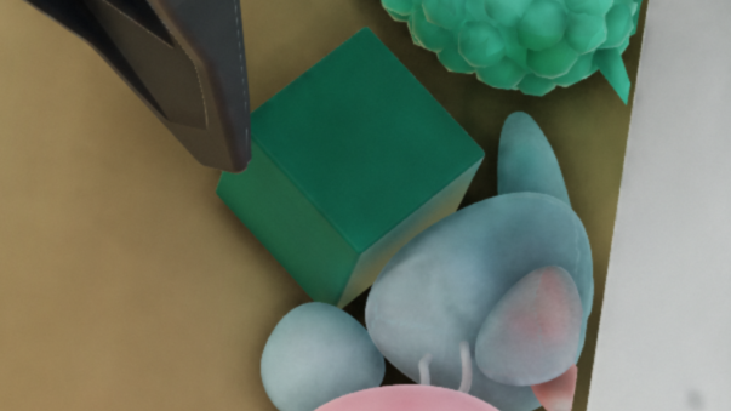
Give the 3D distance separating the light blue toy located at column 518, row 321 and the spot at pixel column 306, row 40.
A) 3.2 centimeters
B) 12.6 centimeters
C) 5.1 centimeters
D) 8.0 centimeters
Answer: D
How far away from the viewer does the light blue toy located at column 518, row 321 sit?
A) 53.4 centimeters
B) 26.1 centimeters
Answer: A
The spot at pixel column 41, row 262 or the spot at pixel column 667, row 210: which one is farther away from the camera?
A) the spot at pixel column 41, row 262
B) the spot at pixel column 667, row 210
Answer: A
Estimate depth: the spot at pixel column 68, row 53.
A) 29.2 centimeters
B) 41.2 centimeters
C) 58.2 centimeters
Answer: C
